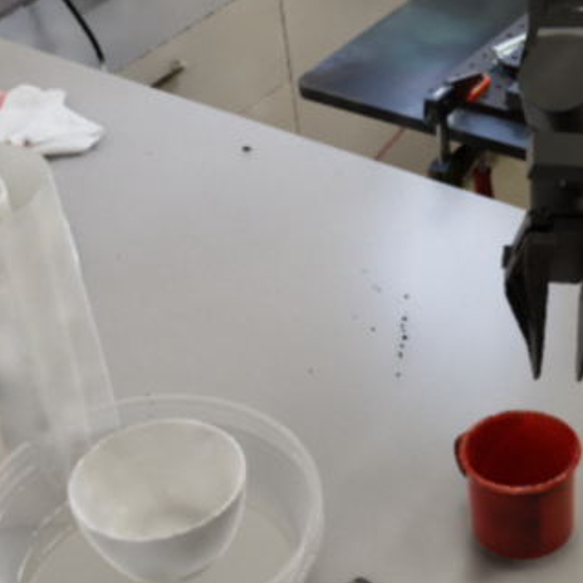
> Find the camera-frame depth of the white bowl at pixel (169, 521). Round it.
1.2 m
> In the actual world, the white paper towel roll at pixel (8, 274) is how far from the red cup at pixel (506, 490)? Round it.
0.4 m
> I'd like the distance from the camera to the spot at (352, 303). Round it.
1.5 m
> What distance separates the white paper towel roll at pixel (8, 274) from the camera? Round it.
1.2 m
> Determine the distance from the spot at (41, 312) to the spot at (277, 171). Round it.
0.5 m
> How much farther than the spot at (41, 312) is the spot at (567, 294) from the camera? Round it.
0.3 m
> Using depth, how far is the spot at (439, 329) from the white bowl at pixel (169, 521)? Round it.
0.3 m
